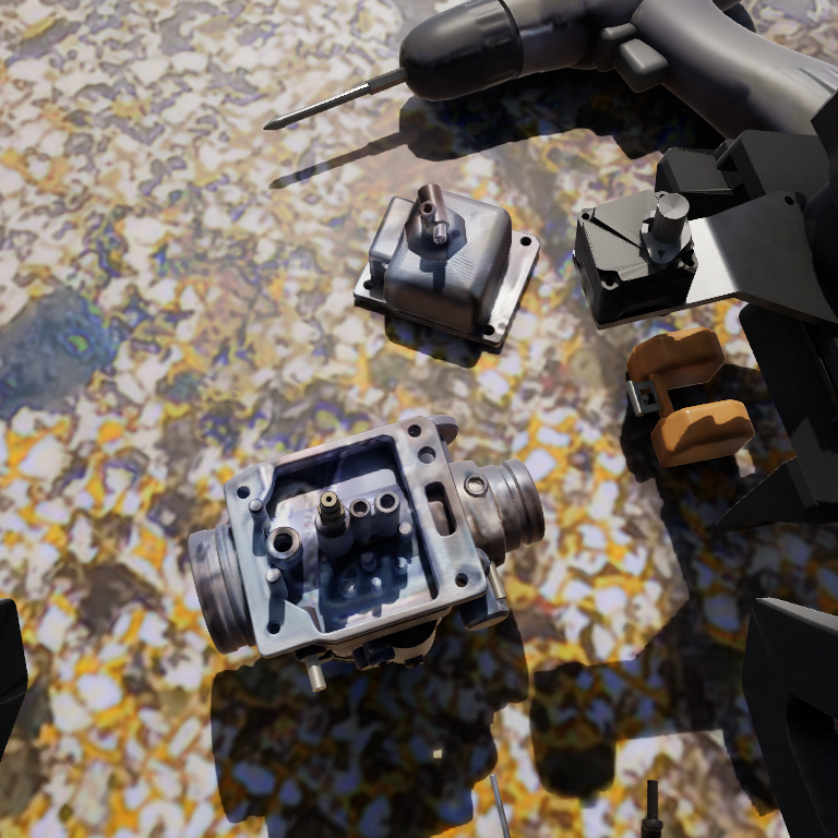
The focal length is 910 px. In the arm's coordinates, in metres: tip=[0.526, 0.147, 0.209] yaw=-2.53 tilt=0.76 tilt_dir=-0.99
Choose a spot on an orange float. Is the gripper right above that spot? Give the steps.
Orange float: pixel (681, 364)
Going straight down, the gripper lands at: (392, 756)
Error right in the image ≈ 0.113 m
Error up in the image ≈ 0.143 m
Image right, in the arm's axes = (cos(yaw), sin(yaw)) = (cos(-2.53), sin(-2.53)) = (-0.819, -0.574)
Image up, in the arm's axes = (-sin(yaw), cos(yaw)) = (0.574, -0.819)
Move = error right × image right + error up × image up = 0.113 × (-0.819, -0.574) + 0.143 × (0.574, -0.819) = (-0.010, -0.182) m
Target = tip + move = (0.526, 0.147) + (-0.010, -0.182) = (0.516, -0.035) m
Length of the move = √((-0.010)² + (-0.182)²) = 0.182 m
Lined up (within 0.02 m)? 0.182 ≥ 0.02, so no
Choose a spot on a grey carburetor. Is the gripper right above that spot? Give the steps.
Grey carburetor: pixel (313, 543)
Going straight down, the gripper lands at: (392, 756)
Error right in the image ≈ -0.024 m
Error up in the image ≈ 0.056 m
Image right, in the arm's axes = (cos(yaw), sin(yaw)) = (cos(-2.53), sin(-2.53)) = (-0.819, -0.574)
Image up, in the arm's axes = (-sin(yaw), cos(yaw)) = (0.574, -0.819)
Move = error right × image right + error up × image up = -0.024 × (-0.819, -0.574) + 0.056 × (0.574, -0.819) = (0.052, -0.032) m
Target = tip + move = (0.526, 0.147) + (0.052, -0.032) = (0.578, 0.115) m
Length of the move = √(0.052² + (-0.032)²) = 0.061 m
Lined up (within 0.02 m)? 0.061 ≥ 0.02, so no
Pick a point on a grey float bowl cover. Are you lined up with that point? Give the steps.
Grey float bowl cover: pixel (468, 270)
Going straight down, the gripper lands at: (392, 756)
Error right in the image ≈ 0.030 m
Error up in the image ≈ 0.185 m
Image right, in the arm's axes = (cos(yaw), sin(yaw)) = (cos(-2.53), sin(-2.53)) = (-0.819, -0.574)
Image up, in the arm's axes = (-sin(yaw), cos(yaw)) = (0.574, -0.819)
Move = error right × image right + error up × image up = 0.030 × (-0.819, -0.574) + 0.185 × (0.574, -0.819) = (0.082, -0.169) m
Target = tip + move = (0.526, 0.147) + (0.082, -0.169) = (0.608, -0.022) m
Length of the move = √(0.082² + (-0.169)²) = 0.188 m
Lined up (within 0.02 m)? 0.188 ≥ 0.02, so no
